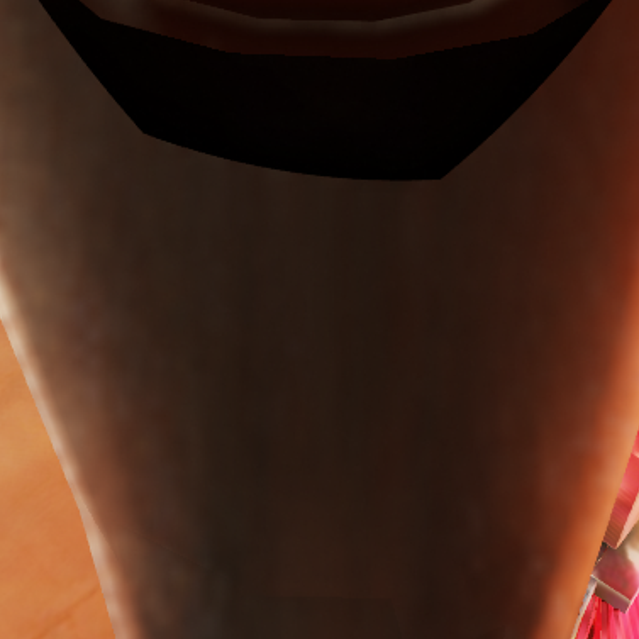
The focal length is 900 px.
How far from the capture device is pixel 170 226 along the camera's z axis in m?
0.019

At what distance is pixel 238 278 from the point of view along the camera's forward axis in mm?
20

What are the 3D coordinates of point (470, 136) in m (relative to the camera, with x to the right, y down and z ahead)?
(0.004, -0.004, 0.021)

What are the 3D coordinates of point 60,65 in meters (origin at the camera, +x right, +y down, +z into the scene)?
(-0.005, -0.005, 0.017)

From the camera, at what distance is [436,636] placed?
0.034m

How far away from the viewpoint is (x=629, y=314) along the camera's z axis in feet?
0.081

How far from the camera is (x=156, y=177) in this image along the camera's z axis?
1.8cm

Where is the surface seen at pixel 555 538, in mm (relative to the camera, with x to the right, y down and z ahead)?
(8, 8, 32)

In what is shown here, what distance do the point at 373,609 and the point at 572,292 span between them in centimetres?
1.5

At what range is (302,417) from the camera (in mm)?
24

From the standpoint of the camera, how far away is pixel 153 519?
0.031 metres

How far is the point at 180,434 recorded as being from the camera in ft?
0.083

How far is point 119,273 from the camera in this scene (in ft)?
0.070
